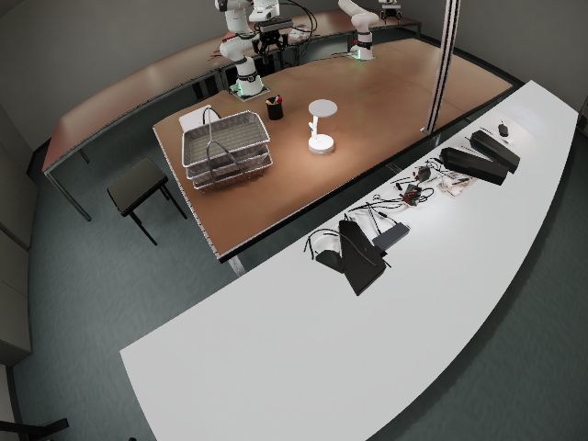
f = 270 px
- measured depth of the white desk lamp at (x=329, y=108) (centimetres): 99
- estimated depth of the black pen holder at (x=275, y=109) (centimetres): 131
- the silver mesh desk tray at (x=241, y=153) observed depth (centimetres): 99
- the point at (x=366, y=17) depth (from camera) (centimetres): 153
- depth to the point at (x=277, y=74) (centimetres): 173
